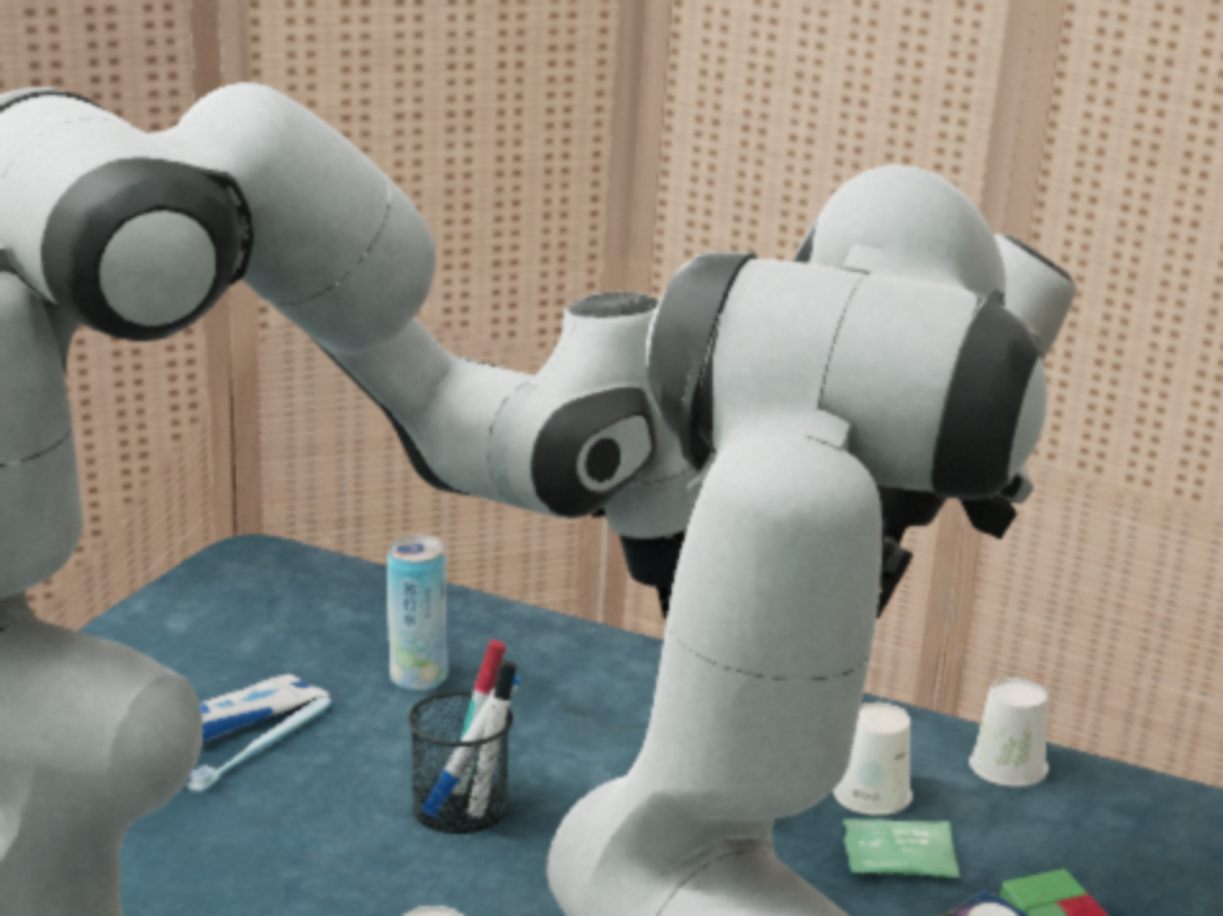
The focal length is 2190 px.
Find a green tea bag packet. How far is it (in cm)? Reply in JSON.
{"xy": [931, 840], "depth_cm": 195.0}
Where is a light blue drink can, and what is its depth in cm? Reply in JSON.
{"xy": [414, 606], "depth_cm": 206.2}
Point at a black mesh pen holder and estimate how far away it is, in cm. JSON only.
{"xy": [447, 817], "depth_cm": 192.3}
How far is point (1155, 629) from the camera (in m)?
2.696
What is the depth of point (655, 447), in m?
1.578
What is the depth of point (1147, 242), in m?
2.506
